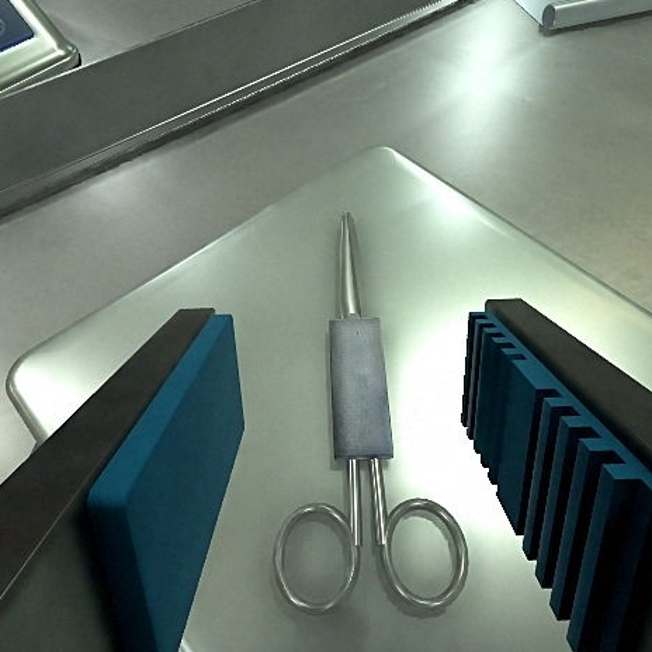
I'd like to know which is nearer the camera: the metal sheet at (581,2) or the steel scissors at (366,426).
the steel scissors

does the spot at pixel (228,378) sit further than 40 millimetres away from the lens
yes

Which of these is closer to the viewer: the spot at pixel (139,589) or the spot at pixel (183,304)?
the spot at pixel (139,589)

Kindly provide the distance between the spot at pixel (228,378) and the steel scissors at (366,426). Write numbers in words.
seventy-seven millimetres

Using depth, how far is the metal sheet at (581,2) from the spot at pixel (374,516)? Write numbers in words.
five hundred eighty-eight millimetres

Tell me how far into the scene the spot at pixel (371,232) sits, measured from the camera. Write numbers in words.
two hundred millimetres

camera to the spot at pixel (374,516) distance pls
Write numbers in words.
one hundred thirty-two millimetres

